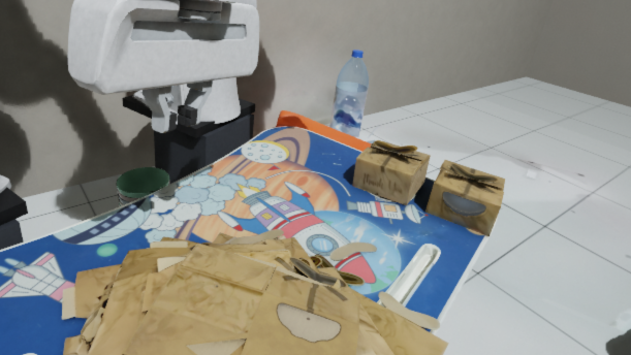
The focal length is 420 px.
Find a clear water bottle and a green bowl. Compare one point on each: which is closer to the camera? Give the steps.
Clear water bottle: at (345, 93), depth ≈ 120.5 cm
Green bowl: at (126, 185), depth ≈ 62.4 cm
Depths: 62.4 < 120.5
Closer to the camera: green bowl
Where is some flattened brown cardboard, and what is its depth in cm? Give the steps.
Location: (314, 341)
Edge pixels: (141, 321), (356, 352)
Span in the image = √((356 - 141)² + (352 - 321)²) = 217 px
Real span ≈ 16.5 cm
Distance = focal length × real span / span in the image = 420 × 16.5 / 217 = 31.9 cm
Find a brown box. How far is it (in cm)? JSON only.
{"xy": [454, 196], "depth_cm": 54.2}
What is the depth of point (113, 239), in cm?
48.0
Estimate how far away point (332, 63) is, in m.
1.38
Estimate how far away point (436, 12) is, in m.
1.59
